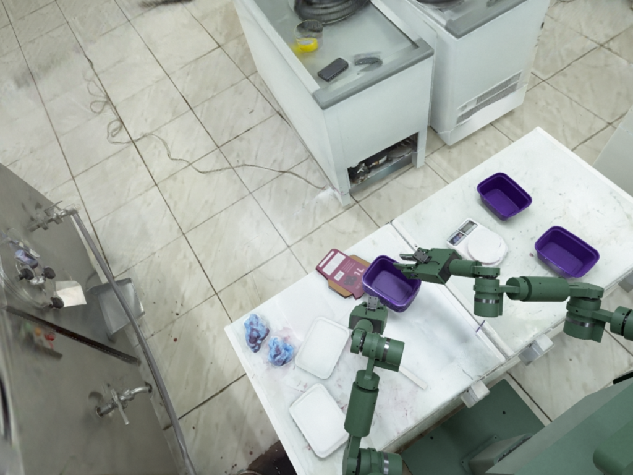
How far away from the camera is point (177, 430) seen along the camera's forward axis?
1.785 metres

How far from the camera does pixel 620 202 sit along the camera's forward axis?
1457 millimetres

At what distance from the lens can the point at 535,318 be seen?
52.20 inches

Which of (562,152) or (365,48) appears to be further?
(365,48)

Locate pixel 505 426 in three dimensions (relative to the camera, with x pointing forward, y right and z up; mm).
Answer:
(1704, 756, -756)

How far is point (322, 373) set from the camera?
1352 mm

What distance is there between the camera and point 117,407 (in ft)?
5.611

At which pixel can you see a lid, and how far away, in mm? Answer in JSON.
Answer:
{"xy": [316, 425], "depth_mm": 1268}

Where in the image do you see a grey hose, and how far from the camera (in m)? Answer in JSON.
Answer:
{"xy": [180, 435], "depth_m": 1.758}

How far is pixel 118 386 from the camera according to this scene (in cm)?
198.3

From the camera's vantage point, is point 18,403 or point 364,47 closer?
point 18,403

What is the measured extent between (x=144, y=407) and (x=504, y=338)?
1705mm

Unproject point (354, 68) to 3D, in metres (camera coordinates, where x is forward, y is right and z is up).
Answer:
(2.005, 0.179, 0.796)

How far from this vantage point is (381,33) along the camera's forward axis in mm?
2090

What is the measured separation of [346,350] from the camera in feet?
4.527

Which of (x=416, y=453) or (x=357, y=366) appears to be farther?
(x=416, y=453)

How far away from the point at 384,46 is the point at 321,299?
1.301 m

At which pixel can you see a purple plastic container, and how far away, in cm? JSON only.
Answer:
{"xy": [508, 195], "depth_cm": 153.2}

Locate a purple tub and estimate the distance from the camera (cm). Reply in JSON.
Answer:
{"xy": [580, 259], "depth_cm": 138.3}

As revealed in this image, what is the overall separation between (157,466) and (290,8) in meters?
2.352

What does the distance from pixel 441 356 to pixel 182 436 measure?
1.131m
